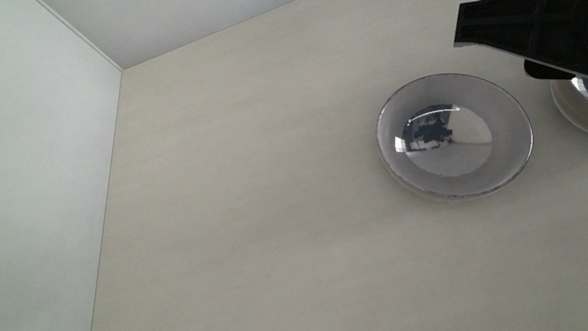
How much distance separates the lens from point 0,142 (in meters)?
0.341

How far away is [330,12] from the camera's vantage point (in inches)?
19.31

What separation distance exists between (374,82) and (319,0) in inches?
8.74

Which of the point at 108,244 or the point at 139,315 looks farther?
the point at 108,244

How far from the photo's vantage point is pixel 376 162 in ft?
1.164

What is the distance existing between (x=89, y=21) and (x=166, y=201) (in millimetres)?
348

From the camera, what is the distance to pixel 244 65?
1.623 ft

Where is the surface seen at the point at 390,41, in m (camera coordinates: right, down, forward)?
(0.151, -0.192, 0.427)

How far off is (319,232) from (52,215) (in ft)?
1.117

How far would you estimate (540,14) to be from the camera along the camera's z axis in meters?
0.132

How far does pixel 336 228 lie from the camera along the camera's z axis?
337mm

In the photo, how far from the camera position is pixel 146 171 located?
1.501 feet

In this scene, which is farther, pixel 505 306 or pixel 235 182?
pixel 235 182

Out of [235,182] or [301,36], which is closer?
[235,182]

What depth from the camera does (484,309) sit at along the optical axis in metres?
0.265

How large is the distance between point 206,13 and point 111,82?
0.736 feet

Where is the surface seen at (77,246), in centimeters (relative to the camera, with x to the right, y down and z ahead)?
(-28.8, 10.8, 39.0)
